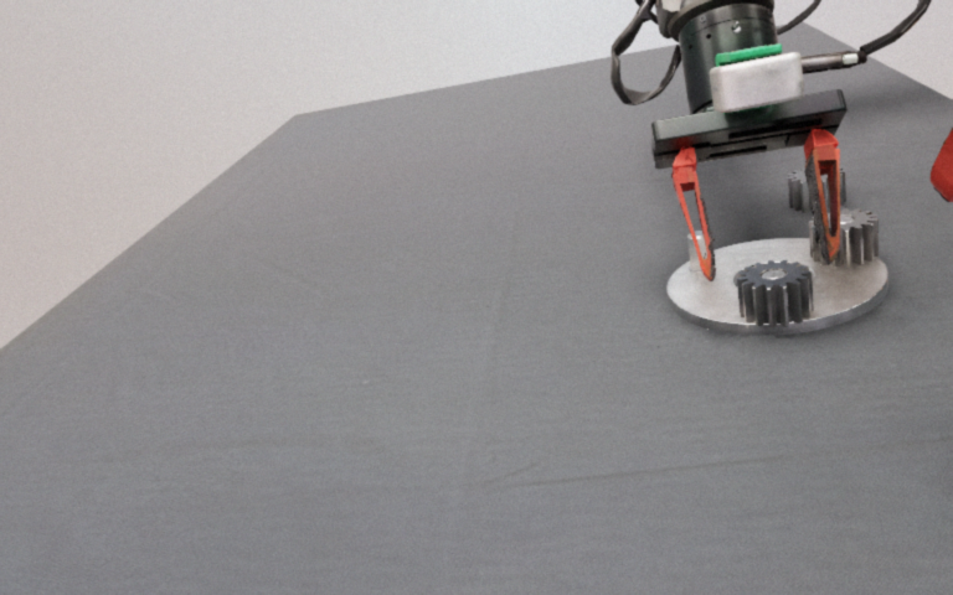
Any idea how wide the gear at pixel (787, 296) is (centimetres)? Round it. Format: JSON
=> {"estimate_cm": 4}
What's the depth of the gear at pixel (787, 296) in this frame (centimetres)? Round it. Format: JSON
=> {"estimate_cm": 52}
